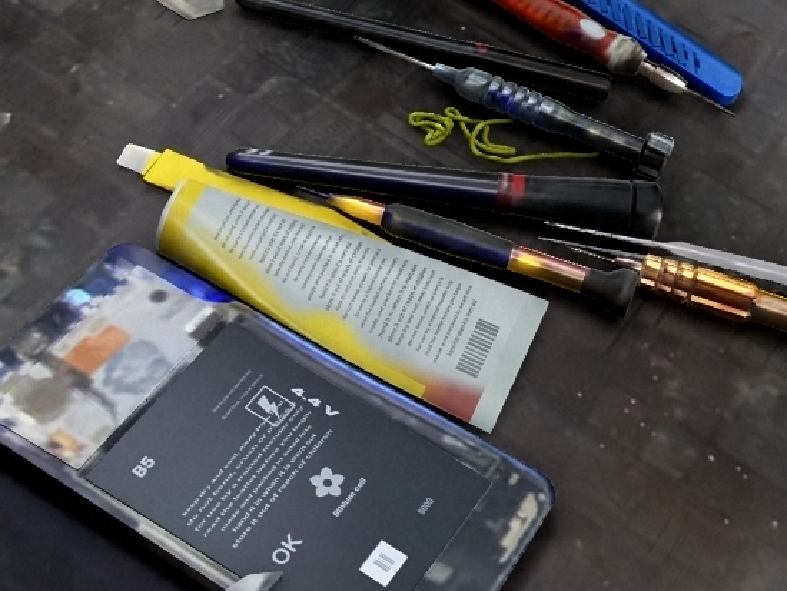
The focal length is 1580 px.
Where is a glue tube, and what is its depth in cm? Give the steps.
Location: (412, 308)
Endpoints: (164, 207), (520, 367)
Apparent span = sqrt((520 - 164)^2 + (367 - 207)^2) = 390 px
Physical span: about 12.9 cm
Depth = focal length * physical span / apparent span = 1580 * 12.9 / 390 = 52.3 cm
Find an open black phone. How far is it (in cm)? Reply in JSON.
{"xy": [158, 414], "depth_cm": 49.0}
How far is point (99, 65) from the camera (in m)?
0.60
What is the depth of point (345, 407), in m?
0.50
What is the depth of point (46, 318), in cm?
51.2
